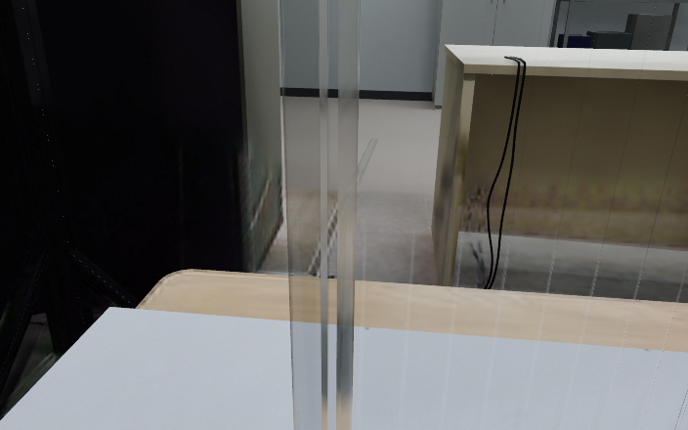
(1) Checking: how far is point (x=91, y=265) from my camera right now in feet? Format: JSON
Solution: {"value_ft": 4.2}
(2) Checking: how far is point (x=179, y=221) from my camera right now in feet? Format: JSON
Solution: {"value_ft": 5.1}
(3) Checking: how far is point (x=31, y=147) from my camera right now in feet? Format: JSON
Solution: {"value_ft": 3.7}
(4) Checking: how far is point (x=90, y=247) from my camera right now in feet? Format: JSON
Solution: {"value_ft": 5.1}
